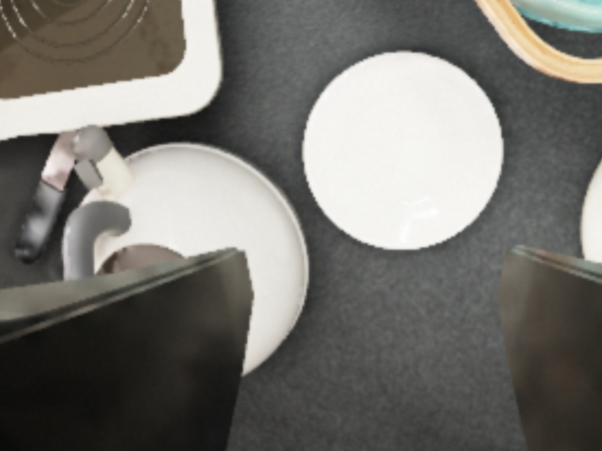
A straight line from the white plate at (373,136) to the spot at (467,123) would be 4.7 cm long.
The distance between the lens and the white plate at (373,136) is 32.3 cm.
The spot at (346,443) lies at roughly 37.0 cm from the camera.
